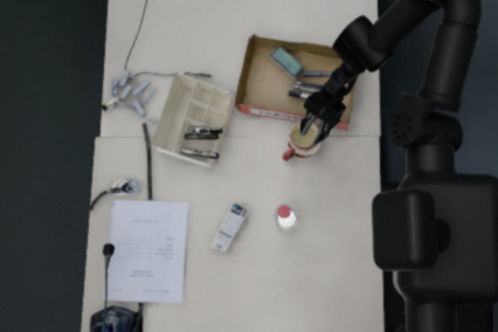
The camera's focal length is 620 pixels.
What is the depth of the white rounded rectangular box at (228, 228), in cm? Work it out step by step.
Physical size ≈ 13.8 cm
Opposite edges: (217, 249), (241, 206)
Apparent size = √((241 − 217)² + (249 − 206)²) = 49 px
Depth = focal length × physical size / apparent size = 620 × 13.8 / 49 = 174.6 cm
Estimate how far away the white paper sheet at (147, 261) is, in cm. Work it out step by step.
Physical size ≈ 28.2 cm
Opposite edges: (146, 301), (150, 201)
Apparent size = √((150 − 146)² + (301 − 201)²) = 100 px
Depth = focal length × physical size / apparent size = 620 × 28.2 / 100 = 174.8 cm
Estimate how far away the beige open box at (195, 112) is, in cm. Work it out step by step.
Physical size ≈ 23.1 cm
Opposite edges: (180, 158), (205, 83)
Apparent size = √((205 − 180)² + (158 − 83)²) = 79 px
Depth = focal length × physical size / apparent size = 620 × 23.1 / 79 = 181.3 cm
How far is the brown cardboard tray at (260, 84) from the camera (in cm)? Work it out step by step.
Physical size ≈ 23.5 cm
Opposite edges: (281, 120), (294, 42)
Apparent size = √((294 − 281)² + (120 − 42)²) = 79 px
Depth = focal length × physical size / apparent size = 620 × 23.5 / 79 = 184.4 cm
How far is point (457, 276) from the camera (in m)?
1.192
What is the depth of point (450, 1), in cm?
125.6
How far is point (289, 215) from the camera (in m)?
1.576
